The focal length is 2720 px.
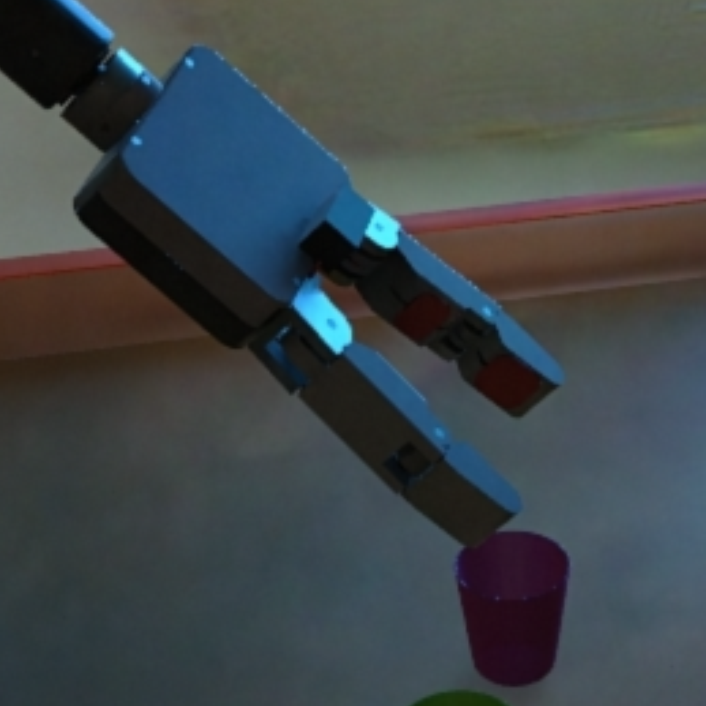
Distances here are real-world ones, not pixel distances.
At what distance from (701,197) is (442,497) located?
3.119ft

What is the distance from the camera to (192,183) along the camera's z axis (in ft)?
4.436

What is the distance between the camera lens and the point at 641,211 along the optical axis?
2.263 m

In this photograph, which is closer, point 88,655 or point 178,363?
point 88,655

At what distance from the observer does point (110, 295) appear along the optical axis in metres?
2.233

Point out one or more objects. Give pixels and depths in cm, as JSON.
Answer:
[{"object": "purple plastic cup", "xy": [508, 598], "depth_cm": 187.0}]

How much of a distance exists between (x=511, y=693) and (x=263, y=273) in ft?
1.898

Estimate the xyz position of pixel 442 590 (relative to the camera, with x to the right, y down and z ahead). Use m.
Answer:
(0.064, 0.169, 1.938)

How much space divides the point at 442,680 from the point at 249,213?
575mm

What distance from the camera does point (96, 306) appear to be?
2237 mm

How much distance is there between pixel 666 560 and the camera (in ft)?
6.409

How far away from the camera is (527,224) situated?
2.254m

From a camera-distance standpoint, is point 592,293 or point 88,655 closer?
point 88,655

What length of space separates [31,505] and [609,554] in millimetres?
435

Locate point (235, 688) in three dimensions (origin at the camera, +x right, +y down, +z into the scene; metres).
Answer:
(-0.079, 0.227, 1.857)

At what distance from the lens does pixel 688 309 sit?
2.245 metres

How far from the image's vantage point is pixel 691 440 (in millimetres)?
2082

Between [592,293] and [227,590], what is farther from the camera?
[592,293]
